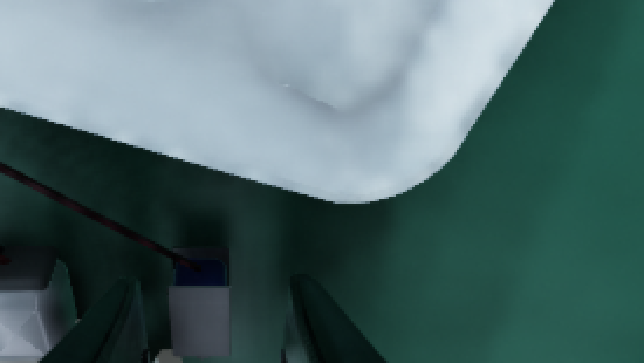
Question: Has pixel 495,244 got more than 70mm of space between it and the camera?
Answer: Yes.

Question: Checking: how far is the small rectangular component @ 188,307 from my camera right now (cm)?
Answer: 9.2cm.

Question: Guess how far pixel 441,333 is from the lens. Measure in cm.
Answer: 12.0cm.

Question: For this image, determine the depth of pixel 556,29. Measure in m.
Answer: 0.089m.

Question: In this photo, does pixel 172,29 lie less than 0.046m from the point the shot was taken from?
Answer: No.

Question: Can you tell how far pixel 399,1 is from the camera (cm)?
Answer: 7.2cm.

